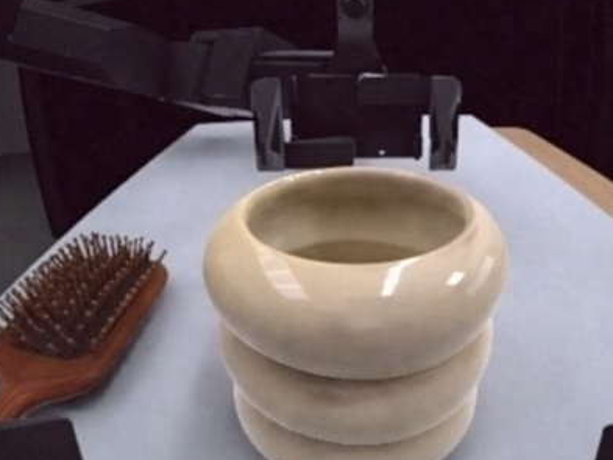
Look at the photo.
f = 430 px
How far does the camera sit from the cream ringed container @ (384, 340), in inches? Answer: 4.0 in
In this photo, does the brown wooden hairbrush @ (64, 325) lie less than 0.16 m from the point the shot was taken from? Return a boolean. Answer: false
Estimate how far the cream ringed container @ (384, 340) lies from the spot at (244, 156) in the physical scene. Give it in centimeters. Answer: 47.7 cm
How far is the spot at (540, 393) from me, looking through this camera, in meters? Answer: 0.173 m
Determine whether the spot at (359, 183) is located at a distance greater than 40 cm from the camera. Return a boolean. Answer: false
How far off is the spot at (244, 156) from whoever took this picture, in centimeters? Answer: 55.2 cm
